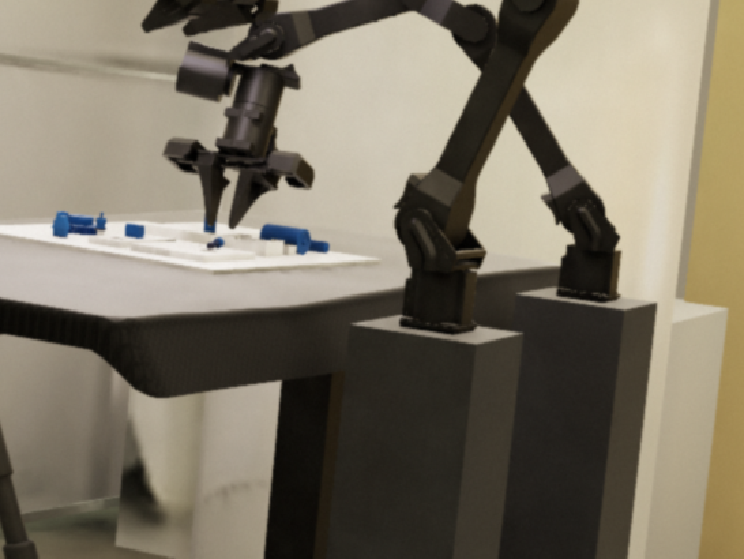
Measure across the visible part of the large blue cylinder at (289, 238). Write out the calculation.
True size ~ 6.6 cm
Endpoints: (260, 233), (310, 243)
Size in pixels = sqrt((310 - 260)**2 + (243 - 233)**2) = 51 px
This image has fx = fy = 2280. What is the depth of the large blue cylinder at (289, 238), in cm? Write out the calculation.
Distance = focal length * true size / size in pixels = 2280 * 6.6 / 51 = 295.1 cm
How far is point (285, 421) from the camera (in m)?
3.276
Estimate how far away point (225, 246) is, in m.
2.874
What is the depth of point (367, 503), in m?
2.349
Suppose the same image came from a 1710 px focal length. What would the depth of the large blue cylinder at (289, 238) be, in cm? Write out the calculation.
Distance = focal length * true size / size in pixels = 1710 * 6.6 / 51 = 221.3 cm
